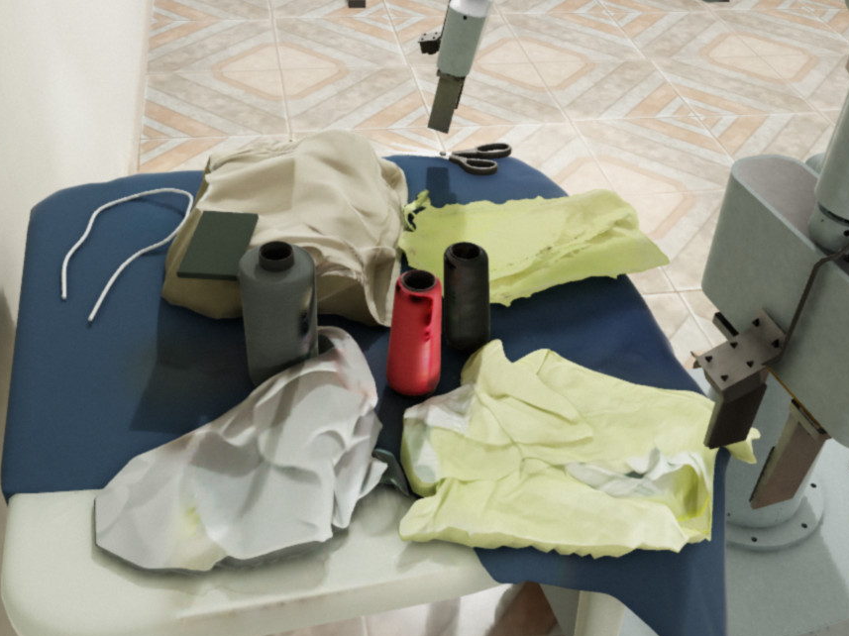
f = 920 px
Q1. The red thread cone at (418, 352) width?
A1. roughly 50 millimetres

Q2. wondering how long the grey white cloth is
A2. roughly 277 millimetres

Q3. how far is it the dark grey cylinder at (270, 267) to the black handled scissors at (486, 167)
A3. roughly 531 millimetres

